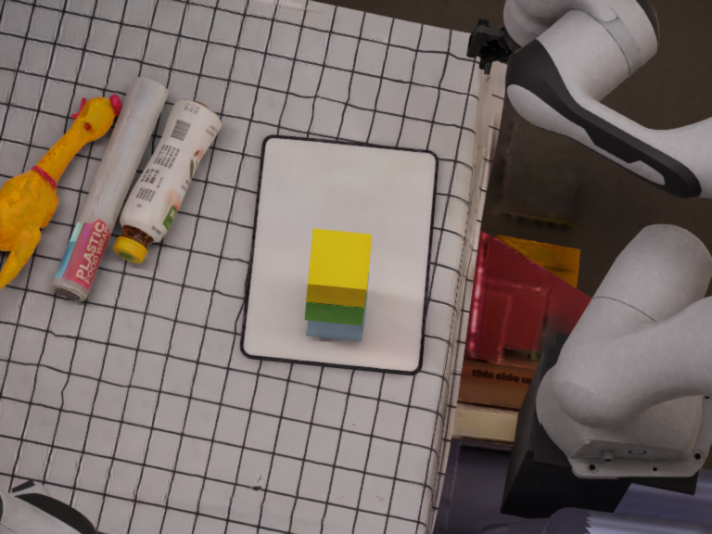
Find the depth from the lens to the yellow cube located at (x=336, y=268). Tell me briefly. Around 3.17 m.
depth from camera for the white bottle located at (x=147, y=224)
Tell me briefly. 3.34 m, roughly.
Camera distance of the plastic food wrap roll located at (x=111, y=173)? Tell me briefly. 3.37 m.
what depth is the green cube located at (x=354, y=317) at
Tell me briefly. Maybe 3.27 m.
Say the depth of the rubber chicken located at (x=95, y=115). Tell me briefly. Approximately 3.40 m.
